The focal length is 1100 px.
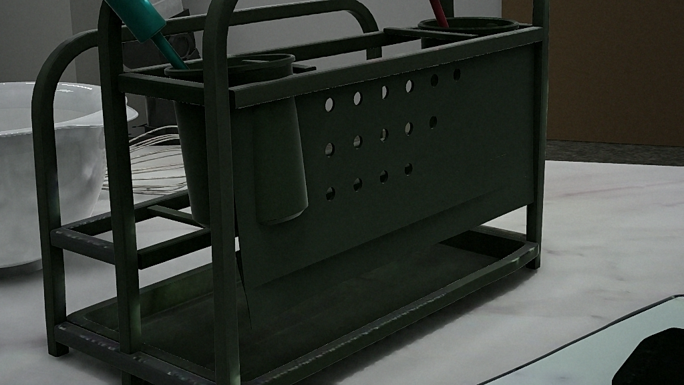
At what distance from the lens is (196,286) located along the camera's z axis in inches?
31.70

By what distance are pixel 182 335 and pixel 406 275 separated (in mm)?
189

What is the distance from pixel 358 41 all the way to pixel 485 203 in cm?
14.8

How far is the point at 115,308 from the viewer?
0.755 m

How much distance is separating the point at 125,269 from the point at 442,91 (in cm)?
24.0

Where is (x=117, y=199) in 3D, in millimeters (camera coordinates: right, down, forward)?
(-131, 4, 645)

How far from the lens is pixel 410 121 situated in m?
0.715

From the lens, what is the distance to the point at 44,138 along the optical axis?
2.252ft

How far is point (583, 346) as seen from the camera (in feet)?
2.346

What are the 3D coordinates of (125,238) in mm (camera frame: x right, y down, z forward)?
(-128, 27, 651)

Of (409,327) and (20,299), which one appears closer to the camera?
(409,327)

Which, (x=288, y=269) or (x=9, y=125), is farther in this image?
(x=9, y=125)

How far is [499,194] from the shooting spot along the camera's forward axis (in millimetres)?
810

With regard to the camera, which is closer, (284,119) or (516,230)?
(284,119)

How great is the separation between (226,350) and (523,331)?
237 millimetres

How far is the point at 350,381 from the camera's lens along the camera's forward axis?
2.242 feet

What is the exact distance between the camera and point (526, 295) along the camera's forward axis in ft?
2.679
